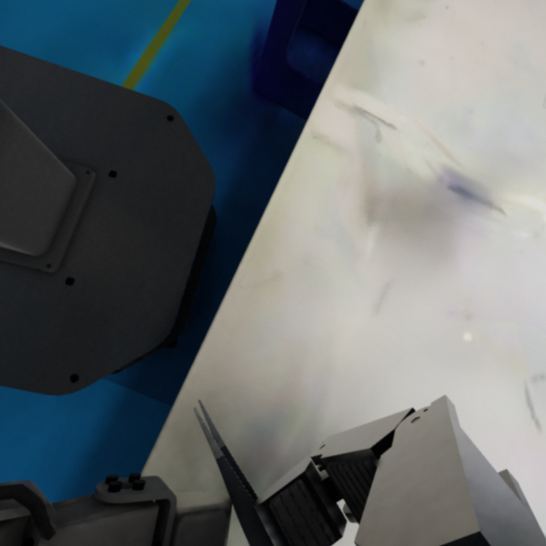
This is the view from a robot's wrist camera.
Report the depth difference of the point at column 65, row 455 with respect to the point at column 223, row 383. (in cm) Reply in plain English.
57.3 cm, approximately.
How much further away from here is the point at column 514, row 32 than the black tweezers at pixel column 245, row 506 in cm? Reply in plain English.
It's 14.0 cm farther away.
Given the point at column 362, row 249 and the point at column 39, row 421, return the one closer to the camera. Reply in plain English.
I'd say the point at column 362, row 249.
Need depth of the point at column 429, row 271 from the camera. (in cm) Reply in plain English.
The point at column 429, row 271 sits about 19.0 cm away.
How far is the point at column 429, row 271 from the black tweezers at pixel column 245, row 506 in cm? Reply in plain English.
approx 16.7 cm
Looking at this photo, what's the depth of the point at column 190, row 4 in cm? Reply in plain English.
The camera is 104.1 cm from the point at column 190, row 4.
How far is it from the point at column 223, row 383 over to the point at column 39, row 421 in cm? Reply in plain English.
roughly 87.6 cm
